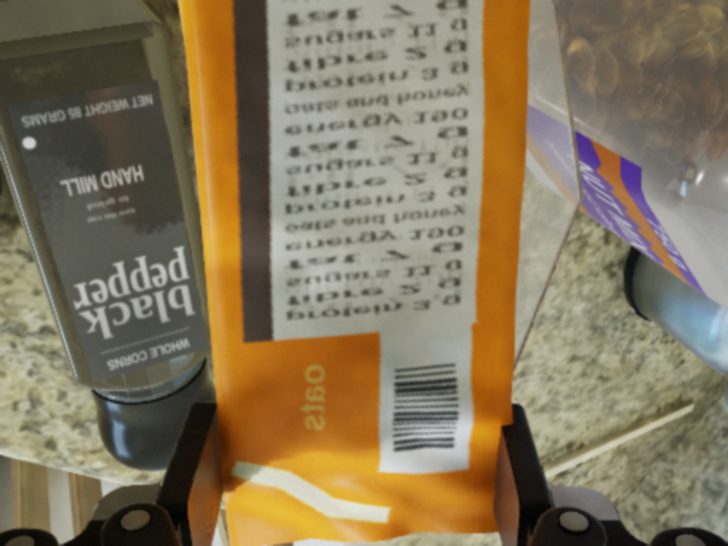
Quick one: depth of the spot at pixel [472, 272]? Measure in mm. 151 millimeters.
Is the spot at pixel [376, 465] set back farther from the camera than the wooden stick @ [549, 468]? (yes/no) No.
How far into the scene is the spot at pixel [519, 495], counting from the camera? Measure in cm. 14.0 centimeters.
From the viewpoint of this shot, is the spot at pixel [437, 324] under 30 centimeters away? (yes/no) Yes.
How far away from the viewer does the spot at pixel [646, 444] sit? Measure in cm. 56.3 centimeters.
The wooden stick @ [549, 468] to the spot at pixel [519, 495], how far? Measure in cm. 39.3 centimeters.
